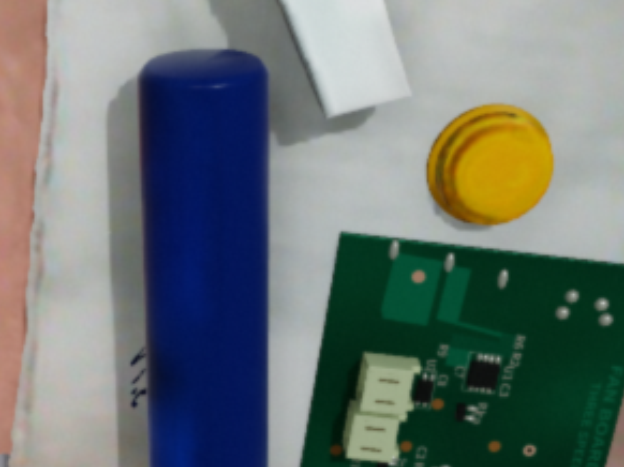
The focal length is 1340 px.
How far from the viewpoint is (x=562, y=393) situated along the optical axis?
0.216 m

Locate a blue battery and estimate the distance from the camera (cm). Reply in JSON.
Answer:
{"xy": [213, 442], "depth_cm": 19.5}

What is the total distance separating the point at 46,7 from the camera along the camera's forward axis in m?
0.191

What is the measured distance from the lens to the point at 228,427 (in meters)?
0.195

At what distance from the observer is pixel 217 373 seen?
0.628ft

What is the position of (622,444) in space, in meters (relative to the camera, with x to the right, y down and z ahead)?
(0.050, 0.034, 0.223)

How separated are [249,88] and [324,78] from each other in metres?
0.011

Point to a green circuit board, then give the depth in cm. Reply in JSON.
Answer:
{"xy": [406, 399], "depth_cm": 20.8}

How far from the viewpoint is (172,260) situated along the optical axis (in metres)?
0.186

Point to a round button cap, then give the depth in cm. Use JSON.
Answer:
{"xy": [515, 153], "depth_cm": 19.9}

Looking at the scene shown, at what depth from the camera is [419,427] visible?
0.708ft

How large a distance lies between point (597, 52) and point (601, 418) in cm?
5.9

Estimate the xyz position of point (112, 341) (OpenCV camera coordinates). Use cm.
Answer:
(-3.1, 1.7, 20.8)

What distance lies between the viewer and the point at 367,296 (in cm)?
20.8

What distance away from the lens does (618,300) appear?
0.212 m
